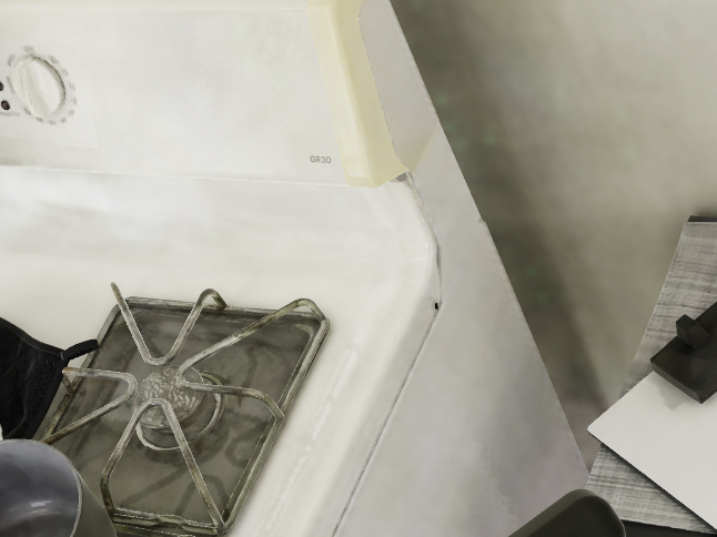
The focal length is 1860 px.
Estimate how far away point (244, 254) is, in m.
1.625
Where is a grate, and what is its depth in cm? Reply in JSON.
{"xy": [292, 305], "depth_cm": 151.7}
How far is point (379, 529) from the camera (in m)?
1.498
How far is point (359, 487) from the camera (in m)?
1.462
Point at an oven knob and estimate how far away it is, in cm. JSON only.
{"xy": [38, 93], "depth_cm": 151.8}
